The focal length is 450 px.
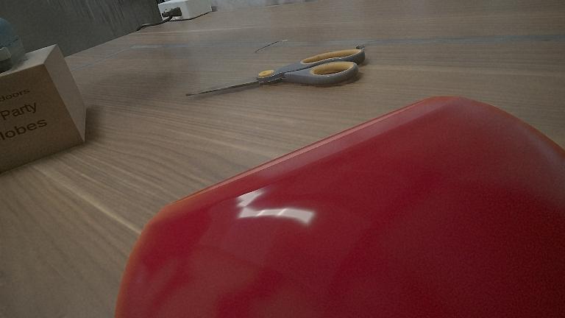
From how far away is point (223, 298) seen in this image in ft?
0.258

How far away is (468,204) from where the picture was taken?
0.078 meters

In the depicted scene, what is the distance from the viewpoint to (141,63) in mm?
771

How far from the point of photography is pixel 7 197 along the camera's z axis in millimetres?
386

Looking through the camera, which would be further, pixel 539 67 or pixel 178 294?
pixel 539 67

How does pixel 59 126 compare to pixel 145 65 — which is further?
pixel 145 65

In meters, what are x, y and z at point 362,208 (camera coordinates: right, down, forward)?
(0.014, 0.009, 0.078)

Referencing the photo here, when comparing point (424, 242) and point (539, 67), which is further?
point (539, 67)

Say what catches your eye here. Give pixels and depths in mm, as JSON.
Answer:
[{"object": "grey scissors", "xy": [301, 73], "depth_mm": 454}]

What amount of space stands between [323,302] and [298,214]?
16 mm

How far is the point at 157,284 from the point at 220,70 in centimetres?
52.9

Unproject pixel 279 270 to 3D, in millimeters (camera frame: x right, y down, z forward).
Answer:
(-1, 19, 76)

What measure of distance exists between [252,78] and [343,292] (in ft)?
1.447

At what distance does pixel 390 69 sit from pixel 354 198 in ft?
1.247

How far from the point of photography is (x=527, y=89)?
0.327 meters

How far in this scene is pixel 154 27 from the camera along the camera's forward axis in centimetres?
116.1

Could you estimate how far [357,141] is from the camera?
90 millimetres

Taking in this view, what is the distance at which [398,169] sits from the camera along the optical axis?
0.269 feet
